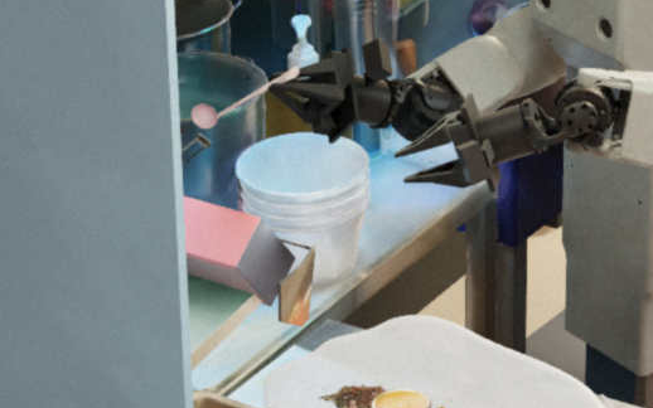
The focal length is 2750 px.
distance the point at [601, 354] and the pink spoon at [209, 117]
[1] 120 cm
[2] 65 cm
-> [2] 65 cm
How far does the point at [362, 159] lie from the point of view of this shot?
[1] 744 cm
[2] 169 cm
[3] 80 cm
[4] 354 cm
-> [4] 354 cm
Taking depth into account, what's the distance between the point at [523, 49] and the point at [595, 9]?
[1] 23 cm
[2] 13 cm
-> [1] 23 cm
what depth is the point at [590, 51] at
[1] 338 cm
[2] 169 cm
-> [1] 338 cm
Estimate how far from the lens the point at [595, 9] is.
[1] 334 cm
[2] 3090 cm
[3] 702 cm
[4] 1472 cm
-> [1] 334 cm
